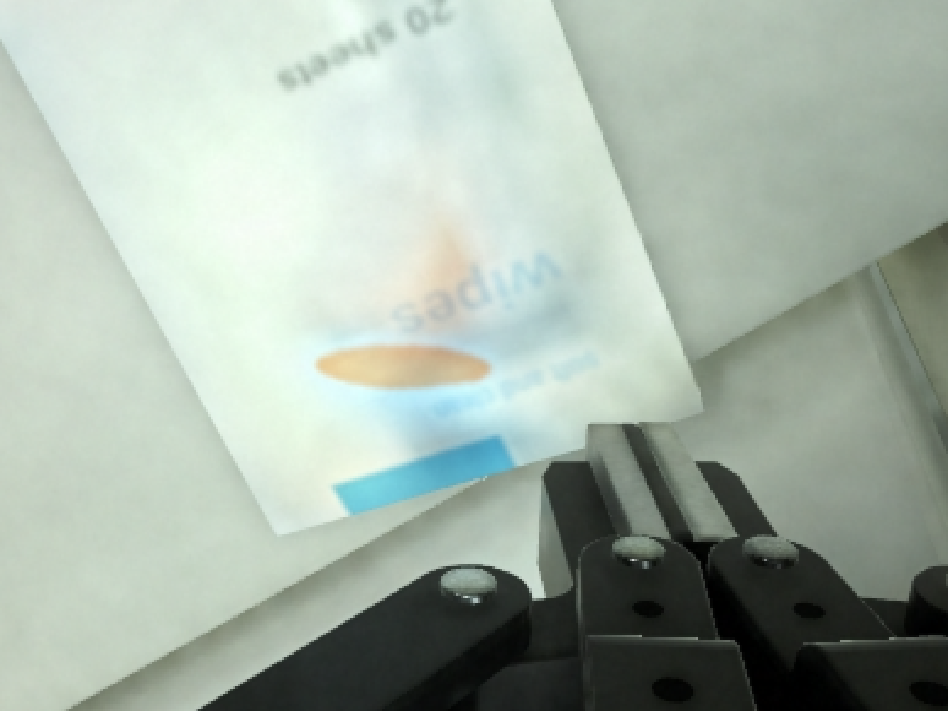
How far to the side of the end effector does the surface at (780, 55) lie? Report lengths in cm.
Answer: right: 5.2
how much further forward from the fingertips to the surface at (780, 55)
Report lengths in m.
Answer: 0.121
